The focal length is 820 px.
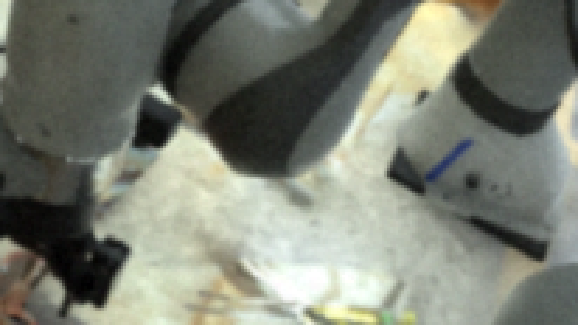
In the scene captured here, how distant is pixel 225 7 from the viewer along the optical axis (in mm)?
478

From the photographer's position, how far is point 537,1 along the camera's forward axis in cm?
82.3

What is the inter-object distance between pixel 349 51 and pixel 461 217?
0.528 meters

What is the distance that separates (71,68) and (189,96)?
0.084 meters

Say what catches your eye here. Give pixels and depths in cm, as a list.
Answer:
- screwdriver (368, 312): 78.1 cm

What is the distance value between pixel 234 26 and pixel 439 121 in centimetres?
49.9

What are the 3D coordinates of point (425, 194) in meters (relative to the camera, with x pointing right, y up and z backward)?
(0.154, -0.037, -0.944)

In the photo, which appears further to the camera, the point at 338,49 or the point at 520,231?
the point at 520,231

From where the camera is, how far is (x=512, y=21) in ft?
2.761

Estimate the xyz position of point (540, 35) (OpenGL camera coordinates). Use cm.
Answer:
(24.2, 12.2, -82.3)

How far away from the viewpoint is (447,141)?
0.921m

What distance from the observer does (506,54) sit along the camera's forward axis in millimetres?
852

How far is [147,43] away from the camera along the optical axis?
0.441m

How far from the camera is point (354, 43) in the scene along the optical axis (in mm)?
462

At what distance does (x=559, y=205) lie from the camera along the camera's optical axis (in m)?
1.010
